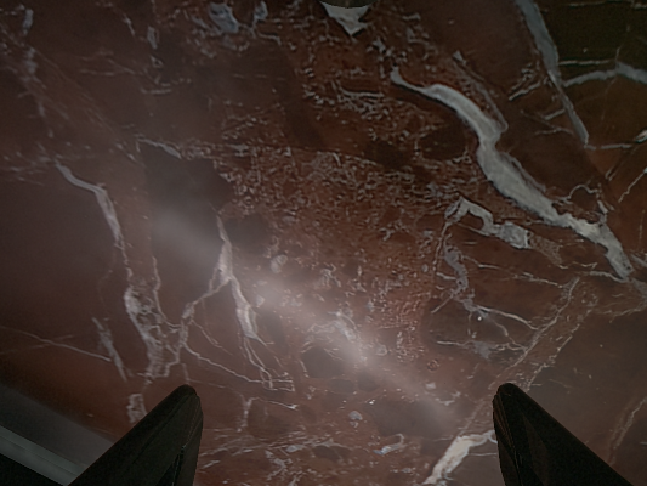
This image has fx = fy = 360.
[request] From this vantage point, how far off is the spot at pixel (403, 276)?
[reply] 5.9 inches
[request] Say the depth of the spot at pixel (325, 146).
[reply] 5.4 inches
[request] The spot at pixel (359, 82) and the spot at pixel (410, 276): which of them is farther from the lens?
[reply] the spot at pixel (410, 276)
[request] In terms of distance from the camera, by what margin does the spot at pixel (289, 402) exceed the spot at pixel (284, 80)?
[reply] 1.5 inches
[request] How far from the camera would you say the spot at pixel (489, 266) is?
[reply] 5.8 inches
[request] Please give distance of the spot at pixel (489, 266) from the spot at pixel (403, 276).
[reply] 1.4 inches
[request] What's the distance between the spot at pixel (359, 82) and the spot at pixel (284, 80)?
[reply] 1.1 inches
